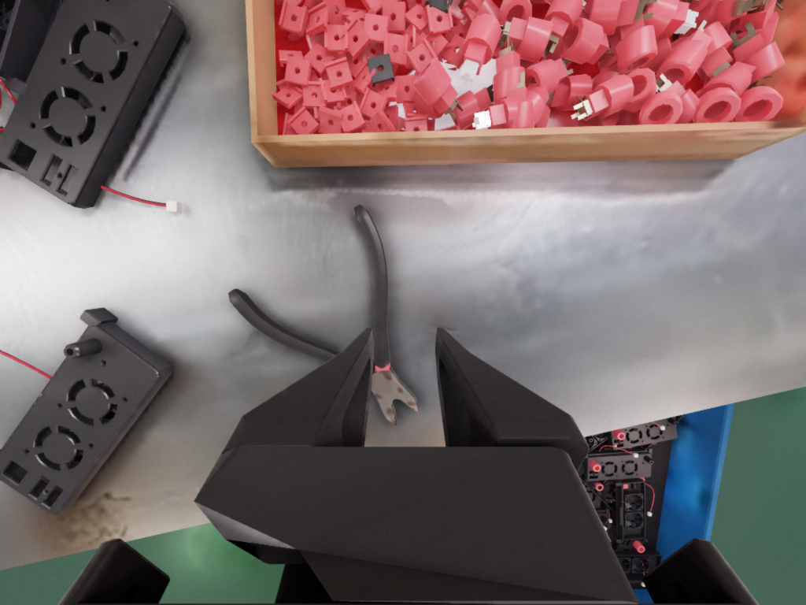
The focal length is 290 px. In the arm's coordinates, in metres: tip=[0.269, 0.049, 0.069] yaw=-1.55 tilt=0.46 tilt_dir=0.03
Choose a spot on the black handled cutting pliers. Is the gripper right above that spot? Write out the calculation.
Black handled cutting pliers: at (382, 391)
Spot straight below the gripper: (404, 316)
Offset right in the image ≈ -0.015 m
Offset up in the image ≈ -0.052 m
Image right, in the arm's axes = (cos(yaw), sin(yaw)) = (cos(-1.55), sin(-1.55)) = (0.021, -1.000)
Image up, in the arm's axes = (-sin(yaw), cos(yaw)) = (1.000, 0.021)
Move = offset right * image right + offset up * image up = -0.015 * (0.021, -1.000) + (-0.052) * (1.000, 0.021) = (-0.052, 0.014) m
Target = tip + move = (0.269, 0.049) + (-0.052, 0.014) = (0.217, 0.063) m
Length of the move = sqrt((-0.052)^2 + 0.014^2) = 0.054 m
Lined up (within 0.02 m)? 0.054 >= 0.02, so no
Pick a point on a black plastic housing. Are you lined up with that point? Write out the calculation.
Black plastic housing: at (70, 415)
Spot straight below the gripper: (404, 316)
Offset right in the image ≈ -0.226 m
Offset up in the image ≈ -0.067 m
Image right, in the arm's axes = (cos(yaw), sin(yaw)) = (cos(-1.55), sin(-1.55)) = (0.021, -1.000)
Image up, in the arm's axes = (-sin(yaw), cos(yaw)) = (1.000, 0.021)
Move = offset right * image right + offset up * image up = -0.226 * (0.021, -1.000) + (-0.067) * (1.000, 0.021) = (-0.072, 0.225) m
Target = tip + move = (0.269, 0.049) + (-0.072, 0.225) = (0.197, 0.274) m
Length of the move = sqrt((-0.072)^2 + 0.225^2) = 0.236 m
Lined up (within 0.02 m)? 0.236 >= 0.02, so no
